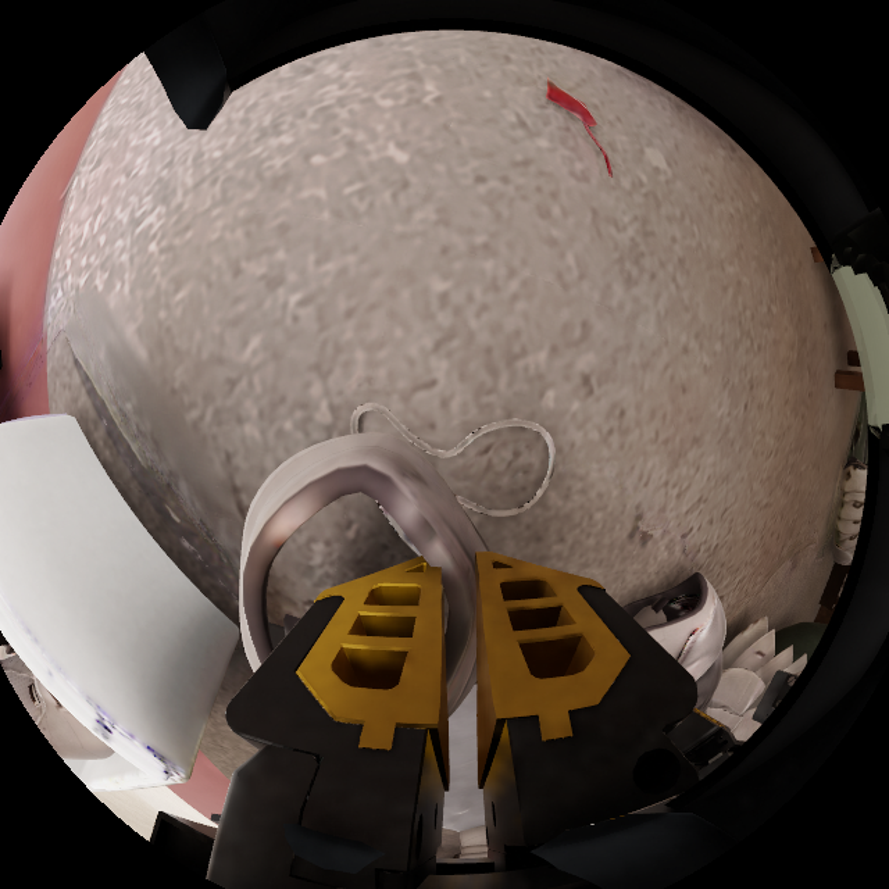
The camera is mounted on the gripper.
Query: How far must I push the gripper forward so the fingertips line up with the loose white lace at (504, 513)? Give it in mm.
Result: Looking down the gripper's axis, the fingertips are behind the loose white lace at (504, 513) by 136 mm.
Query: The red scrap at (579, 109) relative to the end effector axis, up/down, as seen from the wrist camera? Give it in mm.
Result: The vertical component of the red scrap at (579, 109)'s offset from the gripper axis, in the wrist image, is 281 mm up.
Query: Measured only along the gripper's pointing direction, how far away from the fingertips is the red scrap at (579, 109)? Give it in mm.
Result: Looking down the gripper's axis, the fingertips are behind the red scrap at (579, 109) by 242 mm.
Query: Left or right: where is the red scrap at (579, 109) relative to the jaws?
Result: With respect to the fingers, the red scrap at (579, 109) is located on the right.
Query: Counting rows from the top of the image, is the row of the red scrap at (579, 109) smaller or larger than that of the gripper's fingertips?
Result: The row number is smaller for the red scrap at (579, 109).
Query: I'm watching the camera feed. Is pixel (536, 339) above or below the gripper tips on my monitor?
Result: In the picture, pixel (536, 339) is above the gripper tips.
